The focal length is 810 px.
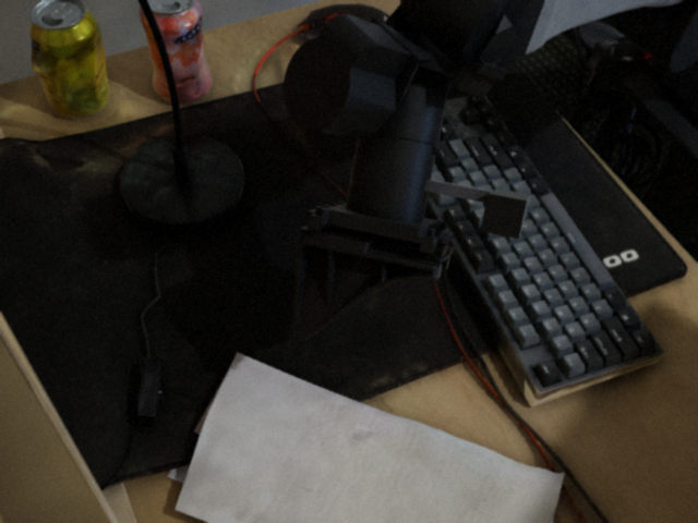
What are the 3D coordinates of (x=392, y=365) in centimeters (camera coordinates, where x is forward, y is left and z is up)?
(71.2, -3.8, -9.2)

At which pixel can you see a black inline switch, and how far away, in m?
[143,414], 0.644 m

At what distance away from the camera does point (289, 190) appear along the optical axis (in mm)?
830

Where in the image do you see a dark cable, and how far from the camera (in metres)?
[447, 292], 0.759 metres

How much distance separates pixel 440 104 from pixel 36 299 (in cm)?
39.7

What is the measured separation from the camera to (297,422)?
662 millimetres

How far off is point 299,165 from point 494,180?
0.668 ft

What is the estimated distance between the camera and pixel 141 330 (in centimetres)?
71.9

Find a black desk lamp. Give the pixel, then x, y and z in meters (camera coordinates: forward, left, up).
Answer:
(171,166), at (0.814, 0.179, 0.096)

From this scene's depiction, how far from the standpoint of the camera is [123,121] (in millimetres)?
883

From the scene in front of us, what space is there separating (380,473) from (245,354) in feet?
0.527

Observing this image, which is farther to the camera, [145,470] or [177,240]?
[177,240]

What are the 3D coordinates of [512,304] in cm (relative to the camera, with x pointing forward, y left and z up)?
(71.8, -14.5, -3.8)

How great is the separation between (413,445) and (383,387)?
0.215ft

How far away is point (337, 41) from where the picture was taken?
488 mm

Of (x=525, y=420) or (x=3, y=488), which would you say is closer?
(x=3, y=488)

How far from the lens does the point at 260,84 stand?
3.053ft

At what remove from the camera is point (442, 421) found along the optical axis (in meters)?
0.687

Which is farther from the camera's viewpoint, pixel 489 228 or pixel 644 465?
pixel 644 465

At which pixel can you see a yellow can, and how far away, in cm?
(53, 52), 80.1 cm

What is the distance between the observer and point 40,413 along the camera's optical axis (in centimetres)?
29.8
